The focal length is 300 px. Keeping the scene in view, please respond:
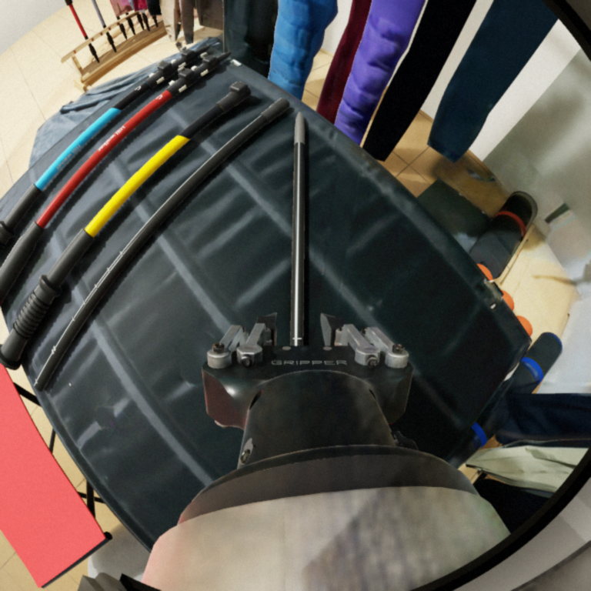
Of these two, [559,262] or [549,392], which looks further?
[559,262]

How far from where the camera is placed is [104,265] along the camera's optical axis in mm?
306

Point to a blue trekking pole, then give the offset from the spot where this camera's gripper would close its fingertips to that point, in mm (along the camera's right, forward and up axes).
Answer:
(136, 93), offset (-258, 111, 341)

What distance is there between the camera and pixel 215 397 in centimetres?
11.4

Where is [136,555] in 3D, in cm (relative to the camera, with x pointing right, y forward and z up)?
(-36.4, 41.8, -59.4)

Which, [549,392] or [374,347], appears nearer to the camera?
[374,347]

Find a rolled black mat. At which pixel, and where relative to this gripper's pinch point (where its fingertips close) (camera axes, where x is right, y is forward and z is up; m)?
(522, 204), offset (0.806, 0.565, 0.342)

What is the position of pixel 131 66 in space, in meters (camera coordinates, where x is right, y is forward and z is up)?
(-0.838, 1.028, 1.174)

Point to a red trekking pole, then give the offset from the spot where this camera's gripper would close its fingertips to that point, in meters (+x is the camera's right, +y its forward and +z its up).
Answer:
(15, 256), offset (-0.386, 0.035, 0.069)

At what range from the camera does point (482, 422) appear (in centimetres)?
66.7

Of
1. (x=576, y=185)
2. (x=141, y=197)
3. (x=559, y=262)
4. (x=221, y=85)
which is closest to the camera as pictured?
(x=141, y=197)

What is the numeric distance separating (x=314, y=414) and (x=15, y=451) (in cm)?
61.3

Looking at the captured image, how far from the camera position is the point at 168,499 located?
253 mm

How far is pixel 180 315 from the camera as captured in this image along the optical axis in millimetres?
298

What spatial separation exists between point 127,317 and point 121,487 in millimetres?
204

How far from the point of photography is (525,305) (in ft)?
2.810

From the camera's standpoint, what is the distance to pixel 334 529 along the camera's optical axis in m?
0.026

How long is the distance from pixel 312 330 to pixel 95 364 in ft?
0.826

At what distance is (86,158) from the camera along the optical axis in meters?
0.339

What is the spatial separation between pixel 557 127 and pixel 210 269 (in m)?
1.132
